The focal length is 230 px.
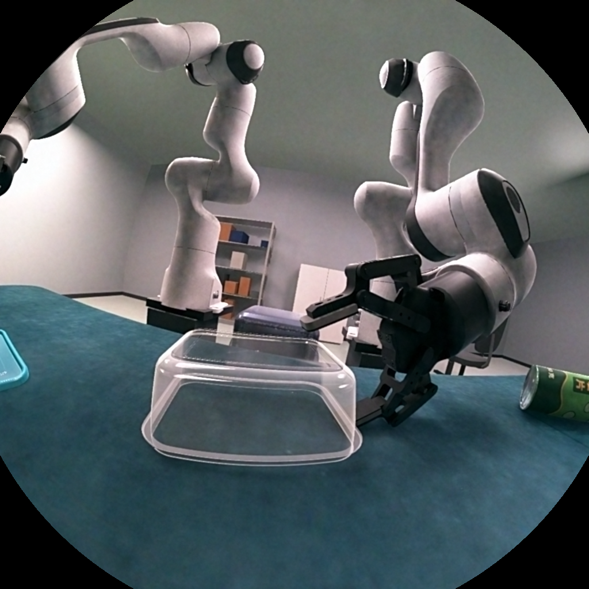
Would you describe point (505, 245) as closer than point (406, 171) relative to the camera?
Yes

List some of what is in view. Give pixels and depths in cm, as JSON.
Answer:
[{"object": "clear plastic container", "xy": [244, 386], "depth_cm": 10.9}, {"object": "green can", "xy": [536, 395], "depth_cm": 15.7}]

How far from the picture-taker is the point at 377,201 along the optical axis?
0.462 m

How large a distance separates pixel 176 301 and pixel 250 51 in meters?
0.589

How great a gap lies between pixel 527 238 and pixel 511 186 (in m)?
0.063

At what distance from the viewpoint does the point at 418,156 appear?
0.298 metres

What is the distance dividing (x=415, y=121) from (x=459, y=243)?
0.375 m

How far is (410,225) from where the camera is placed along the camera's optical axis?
0.954 feet

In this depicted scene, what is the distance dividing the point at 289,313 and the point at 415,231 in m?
0.437

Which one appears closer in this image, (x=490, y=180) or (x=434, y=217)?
(x=490, y=180)

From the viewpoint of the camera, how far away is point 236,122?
1.442ft

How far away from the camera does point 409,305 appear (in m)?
0.164

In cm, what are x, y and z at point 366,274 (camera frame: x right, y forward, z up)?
(4.8, 15.0, 1.4)

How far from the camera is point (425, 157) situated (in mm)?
283

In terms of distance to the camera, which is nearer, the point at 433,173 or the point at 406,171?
the point at 433,173

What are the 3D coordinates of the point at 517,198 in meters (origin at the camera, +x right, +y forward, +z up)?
(0.257, 0.161, 0.111)

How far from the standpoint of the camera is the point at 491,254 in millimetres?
182

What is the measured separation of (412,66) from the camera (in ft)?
0.844
